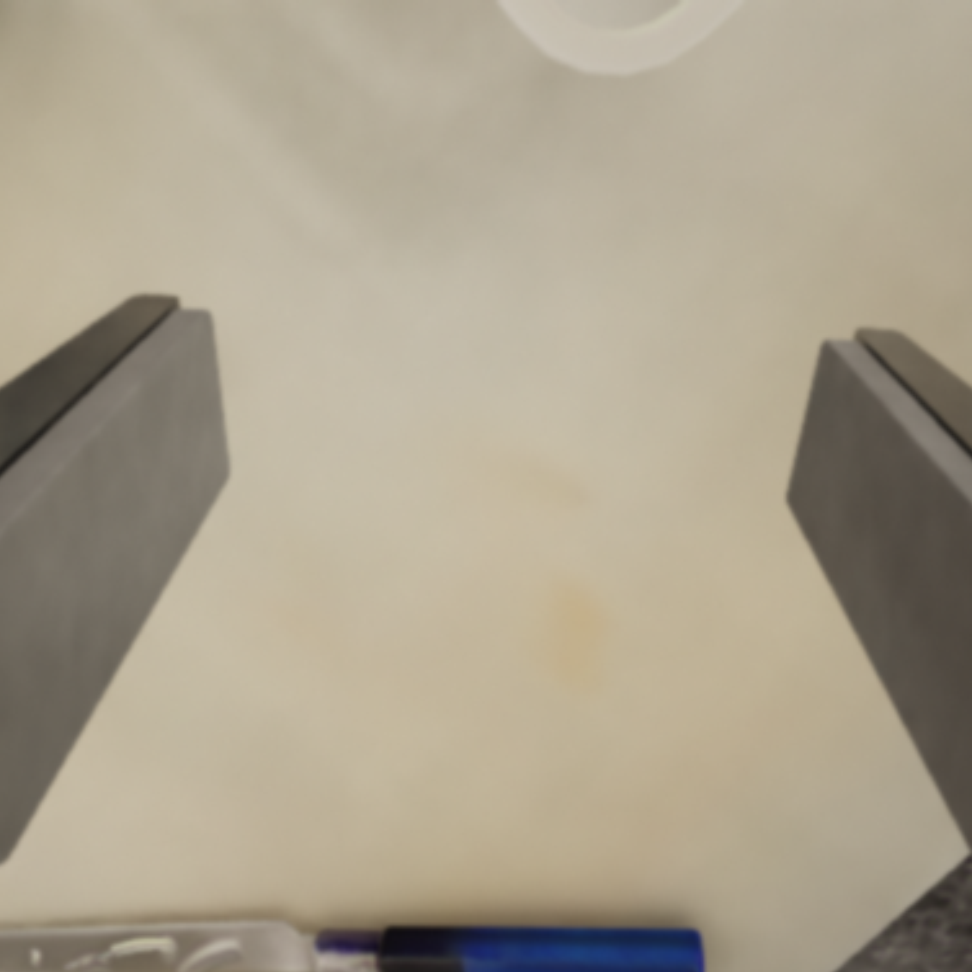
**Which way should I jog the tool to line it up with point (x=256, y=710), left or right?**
left

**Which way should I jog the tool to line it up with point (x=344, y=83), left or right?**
left

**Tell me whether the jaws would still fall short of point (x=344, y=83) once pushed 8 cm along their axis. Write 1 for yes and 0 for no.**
1

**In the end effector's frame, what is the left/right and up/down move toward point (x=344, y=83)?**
left by 4.1 cm, up by 1.5 cm

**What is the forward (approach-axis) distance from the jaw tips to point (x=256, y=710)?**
around 13.5 cm

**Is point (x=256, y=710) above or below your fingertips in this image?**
below

